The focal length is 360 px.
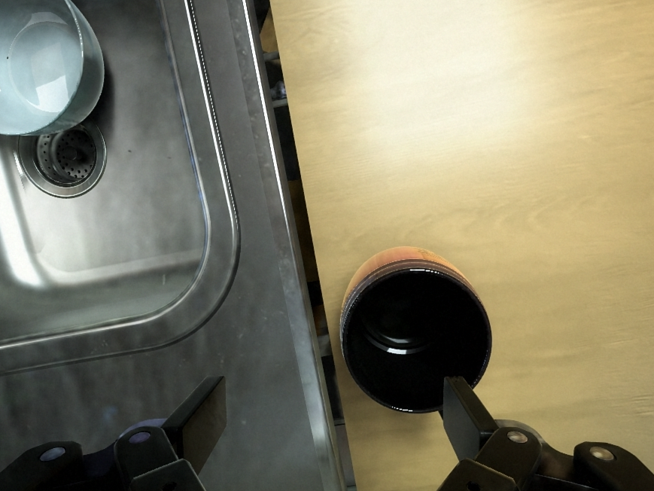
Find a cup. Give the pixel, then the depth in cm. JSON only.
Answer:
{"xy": [413, 291], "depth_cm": 29.3}

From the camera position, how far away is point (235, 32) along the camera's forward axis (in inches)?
11.87

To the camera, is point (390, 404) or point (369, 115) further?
point (369, 115)

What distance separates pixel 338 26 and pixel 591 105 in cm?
20.8

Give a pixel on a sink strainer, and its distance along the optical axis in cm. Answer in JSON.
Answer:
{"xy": [78, 148], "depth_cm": 51.0}

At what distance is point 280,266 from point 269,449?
0.17 meters

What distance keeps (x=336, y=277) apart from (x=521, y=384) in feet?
0.61

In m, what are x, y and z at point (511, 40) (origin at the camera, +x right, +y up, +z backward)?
(0.144, 0.159, -0.276)

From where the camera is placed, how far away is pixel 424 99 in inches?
11.26

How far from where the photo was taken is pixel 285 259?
313 mm

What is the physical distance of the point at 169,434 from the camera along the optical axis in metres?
0.10

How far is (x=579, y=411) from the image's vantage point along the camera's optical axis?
293 mm

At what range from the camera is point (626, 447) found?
0.29 m

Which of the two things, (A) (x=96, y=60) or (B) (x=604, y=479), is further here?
(A) (x=96, y=60)

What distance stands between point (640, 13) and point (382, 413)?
379mm

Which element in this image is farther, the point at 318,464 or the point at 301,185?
the point at 301,185

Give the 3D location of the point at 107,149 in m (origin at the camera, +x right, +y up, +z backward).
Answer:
(-0.277, 0.121, -0.477)

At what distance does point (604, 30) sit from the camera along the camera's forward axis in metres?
0.27

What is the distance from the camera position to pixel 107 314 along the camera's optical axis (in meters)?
0.37
